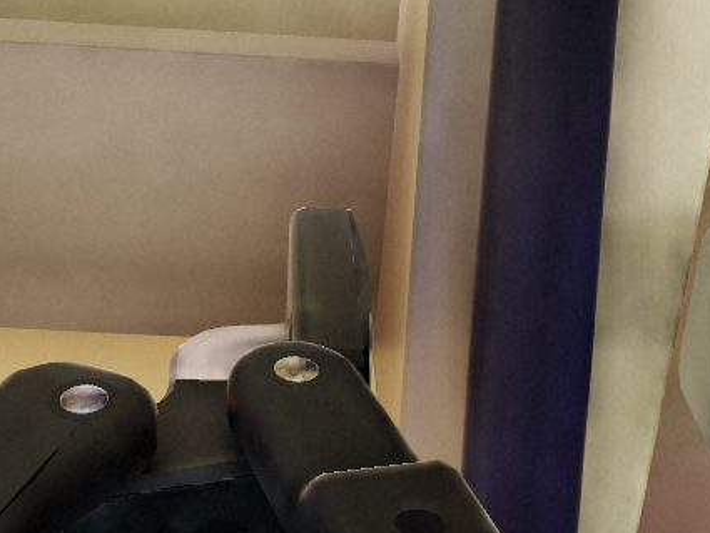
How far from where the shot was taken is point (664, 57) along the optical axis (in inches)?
6.60

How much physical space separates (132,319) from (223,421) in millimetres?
320

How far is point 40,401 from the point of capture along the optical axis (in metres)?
0.12

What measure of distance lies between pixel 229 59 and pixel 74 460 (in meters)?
0.30

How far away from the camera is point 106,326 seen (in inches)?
17.45

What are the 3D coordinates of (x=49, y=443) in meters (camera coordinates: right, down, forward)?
(-0.024, 0.014, 0.113)

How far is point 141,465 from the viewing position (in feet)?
0.39

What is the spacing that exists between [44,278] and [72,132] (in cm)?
4.9

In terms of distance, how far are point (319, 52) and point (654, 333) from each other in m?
0.24

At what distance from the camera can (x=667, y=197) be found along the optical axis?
0.18m

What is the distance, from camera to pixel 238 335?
141 millimetres

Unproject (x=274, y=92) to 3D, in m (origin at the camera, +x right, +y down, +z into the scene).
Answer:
(-0.023, -0.050, 0.412)

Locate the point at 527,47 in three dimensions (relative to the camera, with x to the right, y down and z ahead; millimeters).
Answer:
(18, -23, 149)

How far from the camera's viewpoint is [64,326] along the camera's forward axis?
0.44m

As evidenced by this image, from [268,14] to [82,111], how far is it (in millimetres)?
74

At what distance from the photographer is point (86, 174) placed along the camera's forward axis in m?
0.42

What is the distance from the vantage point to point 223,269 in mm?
436
